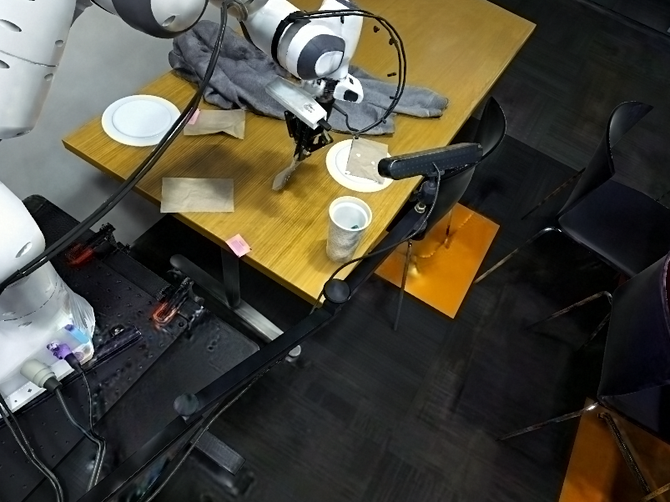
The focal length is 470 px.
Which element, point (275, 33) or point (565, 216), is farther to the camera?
point (565, 216)

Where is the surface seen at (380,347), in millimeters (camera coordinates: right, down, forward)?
(177, 377, 1833)

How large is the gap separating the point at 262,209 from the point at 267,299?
2.617ft

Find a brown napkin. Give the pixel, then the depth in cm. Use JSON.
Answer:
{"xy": [372, 153], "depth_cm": 128.8}

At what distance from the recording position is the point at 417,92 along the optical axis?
4.741ft

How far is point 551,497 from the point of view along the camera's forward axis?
1.605 m

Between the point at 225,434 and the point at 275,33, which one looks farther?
the point at 225,434

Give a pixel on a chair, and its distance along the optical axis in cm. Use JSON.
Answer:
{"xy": [486, 135], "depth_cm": 149.7}

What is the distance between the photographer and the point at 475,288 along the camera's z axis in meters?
2.056

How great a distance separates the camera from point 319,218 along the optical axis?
1152 mm

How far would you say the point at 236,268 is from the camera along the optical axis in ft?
4.955

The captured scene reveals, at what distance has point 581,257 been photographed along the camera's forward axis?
2.255 metres

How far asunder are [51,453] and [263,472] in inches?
35.59

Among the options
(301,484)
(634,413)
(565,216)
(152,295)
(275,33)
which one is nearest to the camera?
(275,33)

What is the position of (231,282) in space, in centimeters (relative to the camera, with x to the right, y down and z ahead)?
(-33.7, 10.4, 156.3)

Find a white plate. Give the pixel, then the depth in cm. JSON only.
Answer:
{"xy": [337, 158], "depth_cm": 126.0}

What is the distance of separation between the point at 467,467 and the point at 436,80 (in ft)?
4.325

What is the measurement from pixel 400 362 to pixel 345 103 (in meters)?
0.979

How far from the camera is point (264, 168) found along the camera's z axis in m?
1.216

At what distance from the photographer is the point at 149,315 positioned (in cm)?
89.1
